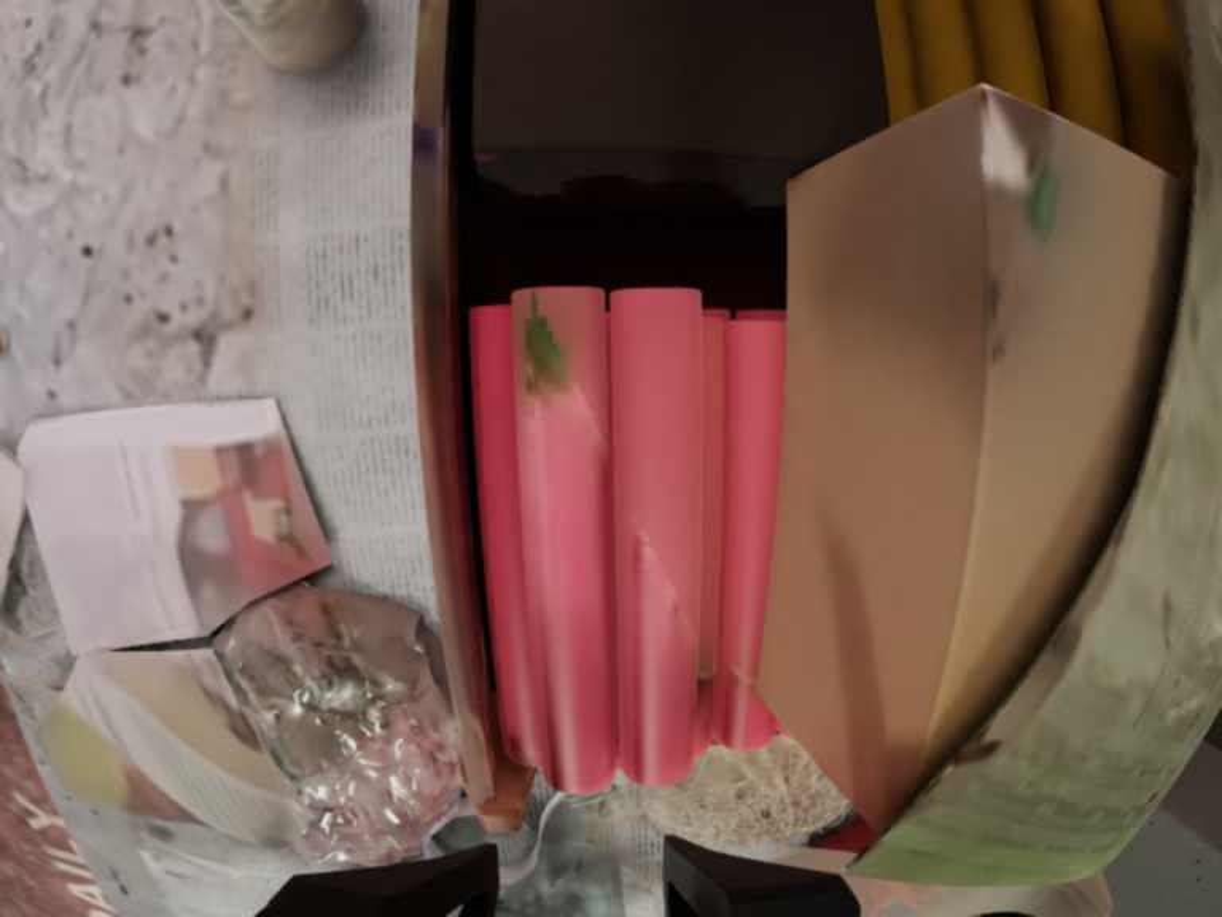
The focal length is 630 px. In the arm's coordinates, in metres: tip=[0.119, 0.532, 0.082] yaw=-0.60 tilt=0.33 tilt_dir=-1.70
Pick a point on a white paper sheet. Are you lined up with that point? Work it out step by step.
White paper sheet: pixel (166, 542)
Going straight down, the gripper lands at: (550, 668)
Error right in the image ~ -0.234 m
Error up in the image ~ 0.018 m
Image right, in the arm's axes = (cos(yaw), sin(yaw)) = (cos(-0.60), sin(-0.60)) = (0.825, -0.565)
Image up, in the arm's axes = (-sin(yaw), cos(yaw)) = (0.565, 0.825)
Move = error right * image right + error up * image up = -0.234 * (0.825, -0.565) + 0.018 * (0.565, 0.825) = (-0.183, 0.147) m
New position = tip + move = (0.119, 0.532) + (-0.183, 0.147) = (-0.064, 0.679) m
Distance to move = sqrt((-0.183)**2 + 0.147**2) = 0.235 m
Lined up (within 0.02 m)? 0.235 >= 0.02, so no
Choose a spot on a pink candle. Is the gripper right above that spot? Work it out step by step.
Pink candle: pixel (579, 464)
Going straight down, the gripper lands at: (550, 668)
Error right in the image ~ 0.013 m
Error up in the image ~ 0.084 m
Image right, in the arm's axes = (cos(yaw), sin(yaw)) = (cos(-0.60), sin(-0.60)) = (0.825, -0.565)
Image up, in the arm's axes = (-sin(yaw), cos(yaw)) = (0.565, 0.825)
Move = error right * image right + error up * image up = 0.013 * (0.825, -0.565) + 0.084 * (0.565, 0.825) = (0.058, 0.062) m
New position = tip + move = (0.119, 0.532) + (0.058, 0.062) = (0.177, 0.594) m
Distance to move = sqrt(0.058**2 + 0.062**2) = 0.085 m
Lined up (within 0.02 m)? 0.085 >= 0.02, so no
